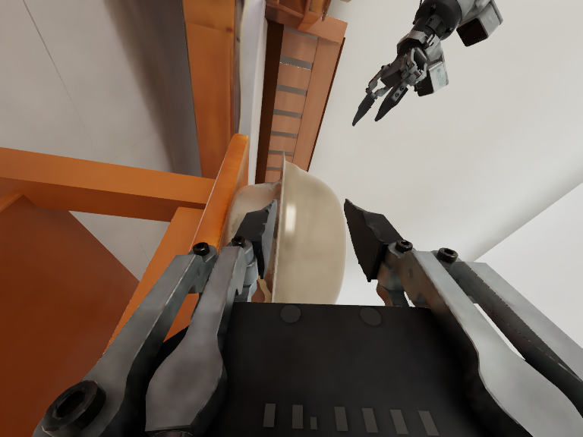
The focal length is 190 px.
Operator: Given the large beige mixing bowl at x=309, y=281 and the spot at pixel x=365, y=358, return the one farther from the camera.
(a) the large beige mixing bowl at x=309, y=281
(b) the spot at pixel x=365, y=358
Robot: (a)
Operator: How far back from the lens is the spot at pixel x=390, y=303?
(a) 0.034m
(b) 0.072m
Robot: (b)
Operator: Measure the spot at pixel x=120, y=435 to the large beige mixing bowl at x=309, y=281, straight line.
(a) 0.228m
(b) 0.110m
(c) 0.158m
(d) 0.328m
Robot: (c)
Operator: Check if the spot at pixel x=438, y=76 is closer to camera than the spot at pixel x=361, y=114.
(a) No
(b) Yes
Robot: (b)
